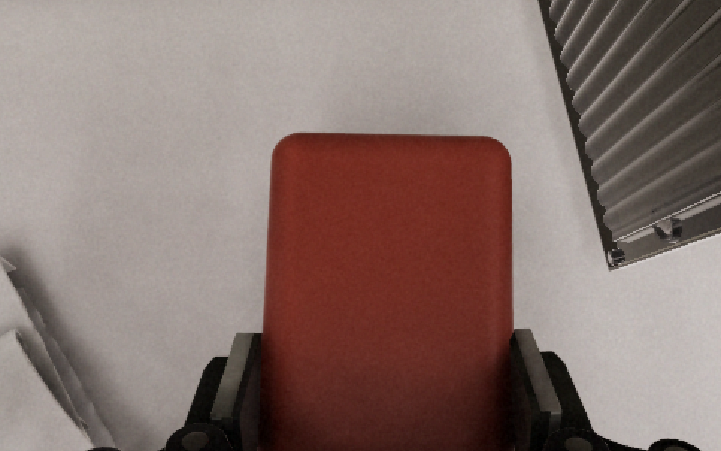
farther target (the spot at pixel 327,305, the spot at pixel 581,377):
the spot at pixel 581,377
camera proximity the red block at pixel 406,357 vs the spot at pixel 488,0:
the red block at pixel 406,357
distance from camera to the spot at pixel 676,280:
37 centimeters
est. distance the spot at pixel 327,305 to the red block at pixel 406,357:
2 centimeters
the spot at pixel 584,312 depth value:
37 centimeters
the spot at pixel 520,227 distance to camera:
38 centimeters
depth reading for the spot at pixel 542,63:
40 centimeters
